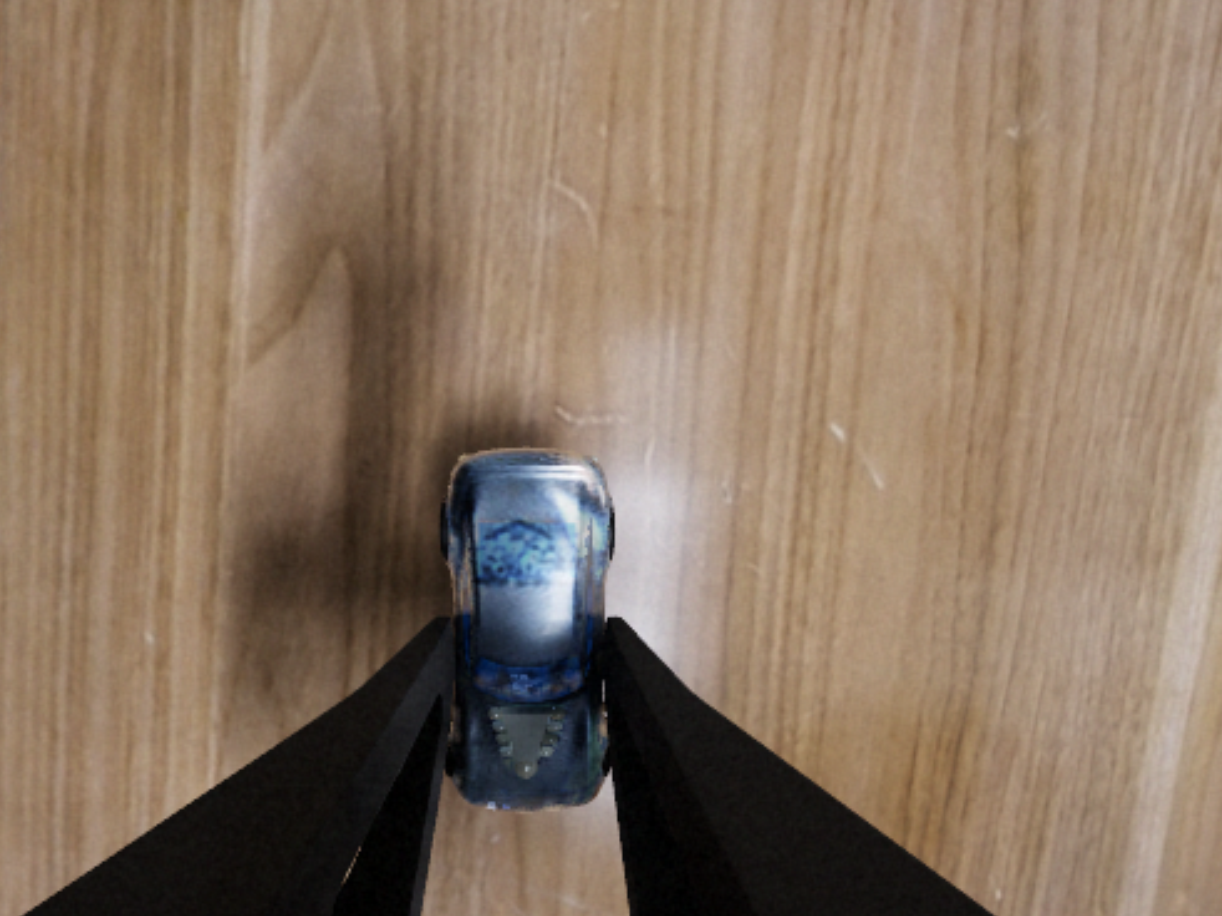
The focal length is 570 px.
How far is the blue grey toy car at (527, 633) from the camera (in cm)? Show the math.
True size ~ 7.4 cm
Opposite edges: (527, 448), (527, 813)
Size in the image = 813 - 448 = 365 px
Depth = focal length * true size / size in the image = 570 * 7.4 / 365 = 11.6 cm
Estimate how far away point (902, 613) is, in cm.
16.3
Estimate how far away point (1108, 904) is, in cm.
17.0
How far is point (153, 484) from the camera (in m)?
0.155
